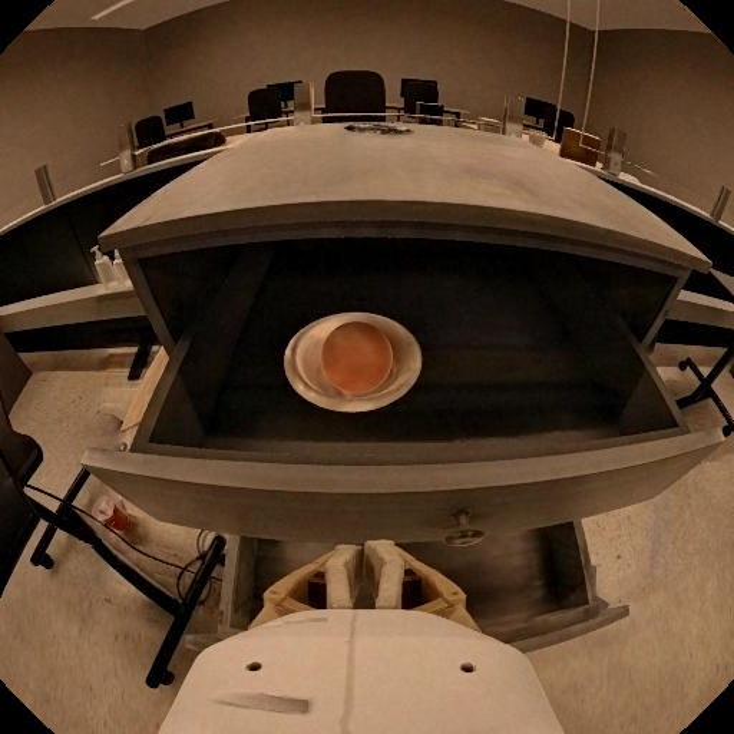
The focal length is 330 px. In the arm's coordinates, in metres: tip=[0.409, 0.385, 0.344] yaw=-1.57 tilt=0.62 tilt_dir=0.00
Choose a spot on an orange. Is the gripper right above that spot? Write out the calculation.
Orange: at (353, 357)
Spot straight below the gripper: (366, 592)
Error right in the image ≈ -0.013 m
Error up in the image ≈ 0.190 m
Image right, in the arm's axes = (cos(yaw), sin(yaw)) = (cos(-1.57), sin(-1.57)) = (0.001, -1.000)
Image up, in the arm's axes = (-sin(yaw), cos(yaw)) = (1.000, 0.001)
Move = error right × image right + error up × image up = -0.013 × (0.001, -1.000) + 0.190 × (1.000, 0.001) = (0.190, 0.013) m
New position = tip + move = (0.409, 0.385) + (0.190, 0.013) = (0.599, 0.398) m
Length of the move = √(0.190² + 0.013²) = 0.190 m
Lined up (within 0.02 m)? 0.190 ≥ 0.02, so no
